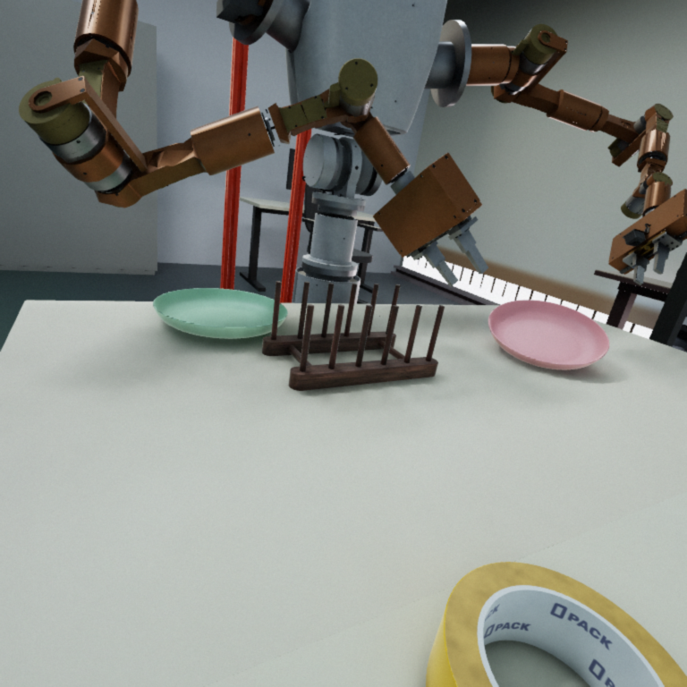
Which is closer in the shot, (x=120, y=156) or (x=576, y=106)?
(x=120, y=156)

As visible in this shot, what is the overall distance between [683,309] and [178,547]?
1964mm

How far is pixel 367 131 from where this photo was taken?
578 mm

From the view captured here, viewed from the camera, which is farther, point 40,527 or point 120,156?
point 120,156

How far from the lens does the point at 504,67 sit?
959 mm

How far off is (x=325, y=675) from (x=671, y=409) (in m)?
0.62

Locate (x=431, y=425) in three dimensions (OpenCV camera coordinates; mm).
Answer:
(94, 87, 448)

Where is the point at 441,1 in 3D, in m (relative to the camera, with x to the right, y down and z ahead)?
(0.195, -0.680, 0.833)

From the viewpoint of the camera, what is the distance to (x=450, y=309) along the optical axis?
0.95 meters

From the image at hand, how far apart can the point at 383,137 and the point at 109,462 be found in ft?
1.69

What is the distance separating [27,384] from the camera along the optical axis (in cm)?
40.4

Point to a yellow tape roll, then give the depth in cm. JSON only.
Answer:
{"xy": [596, 650], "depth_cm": 21.5}

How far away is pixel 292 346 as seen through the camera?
55.5cm

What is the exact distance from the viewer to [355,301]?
102.9cm

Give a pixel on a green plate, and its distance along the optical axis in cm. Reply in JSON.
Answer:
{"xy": [229, 311], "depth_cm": 68.3}

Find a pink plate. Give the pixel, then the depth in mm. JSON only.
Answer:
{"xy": [543, 341], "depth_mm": 733}

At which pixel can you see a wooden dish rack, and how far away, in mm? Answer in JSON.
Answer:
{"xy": [346, 372], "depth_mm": 496}

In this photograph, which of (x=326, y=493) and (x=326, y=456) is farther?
(x=326, y=456)

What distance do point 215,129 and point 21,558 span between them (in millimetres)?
490

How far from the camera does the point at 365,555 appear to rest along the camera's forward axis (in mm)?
275

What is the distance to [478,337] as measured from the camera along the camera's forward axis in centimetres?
77.8
